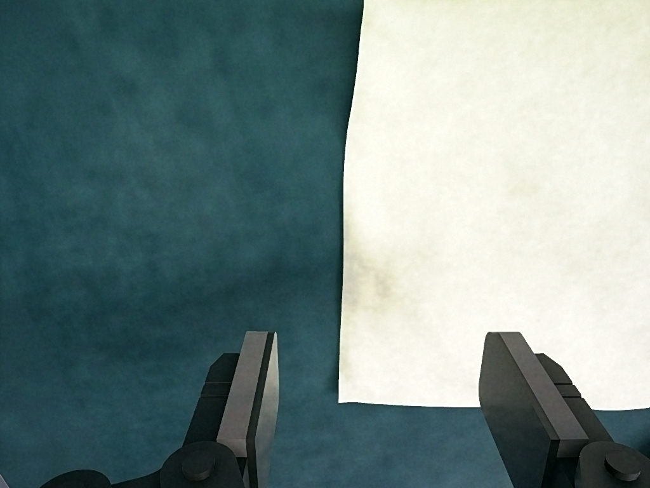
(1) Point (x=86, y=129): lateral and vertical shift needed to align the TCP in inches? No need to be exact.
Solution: 3 left, 2 up
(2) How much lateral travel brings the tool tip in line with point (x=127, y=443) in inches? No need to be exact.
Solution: 4 left
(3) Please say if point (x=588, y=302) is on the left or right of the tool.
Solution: right
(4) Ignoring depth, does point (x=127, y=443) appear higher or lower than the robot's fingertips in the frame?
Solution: lower
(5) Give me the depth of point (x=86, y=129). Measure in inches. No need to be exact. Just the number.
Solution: 7
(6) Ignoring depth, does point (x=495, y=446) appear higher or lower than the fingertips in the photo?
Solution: lower
